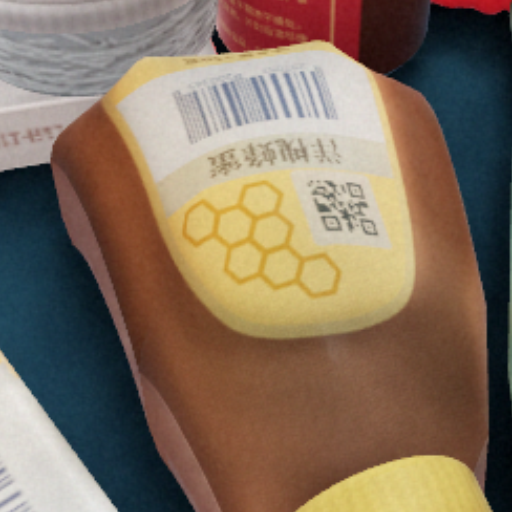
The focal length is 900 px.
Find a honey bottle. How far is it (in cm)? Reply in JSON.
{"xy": [301, 309], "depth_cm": 13.5}
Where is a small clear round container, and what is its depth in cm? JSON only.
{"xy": [11, 59], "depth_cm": 18.6}
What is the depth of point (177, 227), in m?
0.147
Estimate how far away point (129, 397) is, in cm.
16.5
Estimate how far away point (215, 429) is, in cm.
13.2
